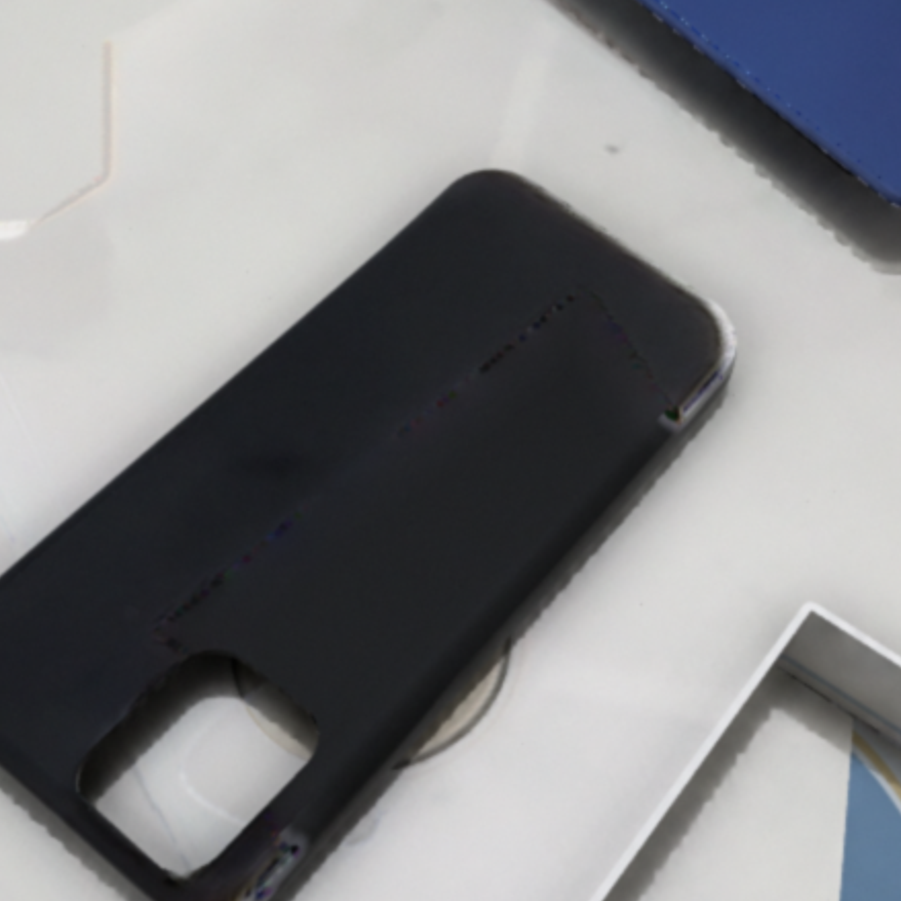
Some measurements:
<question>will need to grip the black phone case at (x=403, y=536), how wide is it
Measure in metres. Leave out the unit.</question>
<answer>0.073</answer>
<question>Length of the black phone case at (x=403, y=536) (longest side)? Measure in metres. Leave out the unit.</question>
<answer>0.154</answer>
